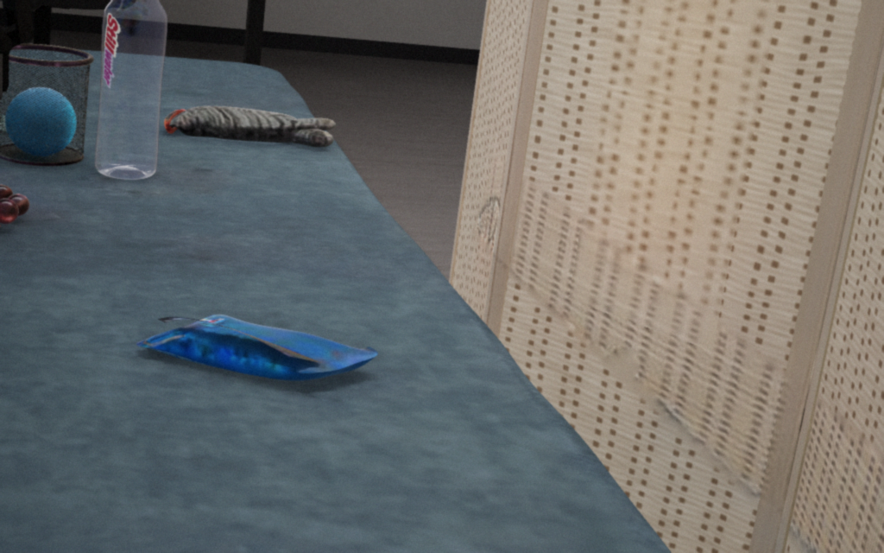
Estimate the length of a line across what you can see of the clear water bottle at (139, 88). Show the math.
True size ≈ 5.3 cm
Edge pixels: (100, 87), (161, 90)
Size in pixels = √((161 − 100)² + (90 − 87)²) = 61 px
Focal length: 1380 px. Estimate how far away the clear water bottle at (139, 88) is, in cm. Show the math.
Distance = focal length × true size ÷ size in pixels = 1380 × 5.3 ÷ 61 = 119.9 cm
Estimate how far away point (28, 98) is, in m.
1.23
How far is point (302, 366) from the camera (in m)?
0.82
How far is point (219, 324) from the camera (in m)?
0.85
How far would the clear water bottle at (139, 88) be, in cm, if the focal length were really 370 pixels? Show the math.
Distance = focal length × true size ÷ size in pixels = 370 × 5.3 ÷ 61 = 32.1 cm
